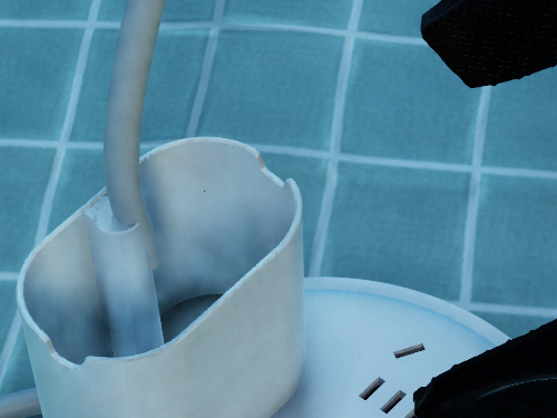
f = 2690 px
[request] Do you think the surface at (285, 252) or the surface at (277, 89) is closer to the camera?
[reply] The surface at (285, 252)
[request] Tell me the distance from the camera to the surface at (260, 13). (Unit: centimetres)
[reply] 76.4 cm
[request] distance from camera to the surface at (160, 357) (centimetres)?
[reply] 57.7 cm
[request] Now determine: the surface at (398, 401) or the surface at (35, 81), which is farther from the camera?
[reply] The surface at (35, 81)
